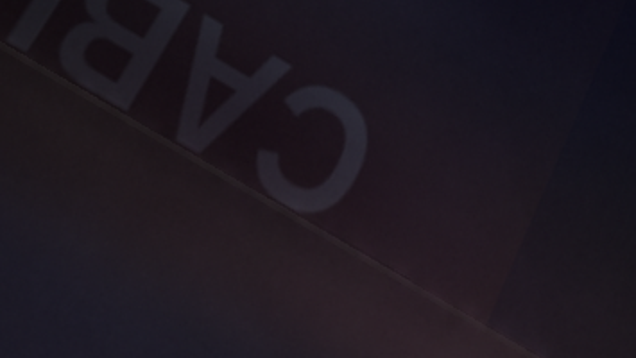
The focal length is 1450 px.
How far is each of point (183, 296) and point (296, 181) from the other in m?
0.028

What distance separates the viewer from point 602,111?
25.1 cm

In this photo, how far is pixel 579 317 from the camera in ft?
0.779

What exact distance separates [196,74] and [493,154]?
52 mm

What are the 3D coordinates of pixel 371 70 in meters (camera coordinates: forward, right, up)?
(0.240, 0.009, 0.018)

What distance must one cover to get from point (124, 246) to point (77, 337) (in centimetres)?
2.0

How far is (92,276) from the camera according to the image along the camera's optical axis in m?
0.239

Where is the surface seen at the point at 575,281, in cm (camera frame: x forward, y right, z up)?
(23.9, 4.2, -1.7)

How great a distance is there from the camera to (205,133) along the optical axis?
0.227 meters

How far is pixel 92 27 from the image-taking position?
226 mm

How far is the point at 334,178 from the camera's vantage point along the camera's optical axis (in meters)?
0.231

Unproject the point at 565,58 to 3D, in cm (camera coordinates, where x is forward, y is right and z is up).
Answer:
(25.2, 4.3, 2.1)

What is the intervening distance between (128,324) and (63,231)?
19 millimetres

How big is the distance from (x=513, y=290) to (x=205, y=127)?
0.056m

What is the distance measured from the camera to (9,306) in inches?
9.59

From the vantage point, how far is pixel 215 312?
0.240m

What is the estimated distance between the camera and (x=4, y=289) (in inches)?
9.54
